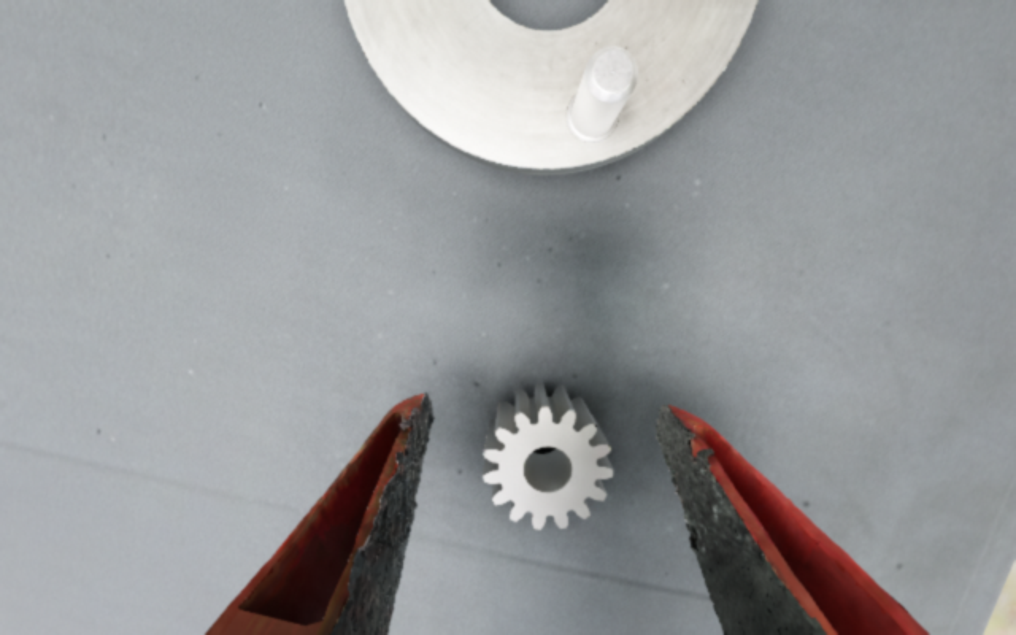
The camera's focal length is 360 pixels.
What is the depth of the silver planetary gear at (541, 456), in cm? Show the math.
True span ≈ 3.9 cm
Edges: (484, 456), (606, 456)
Span in pixels = 606 − 484 = 122 px
Distance from the camera = focal length × true span / span in pixels = 360 × 3.9 / 122 = 11.5 cm
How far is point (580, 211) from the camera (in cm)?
13.0
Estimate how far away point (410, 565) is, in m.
0.15
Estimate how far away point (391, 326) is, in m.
0.14
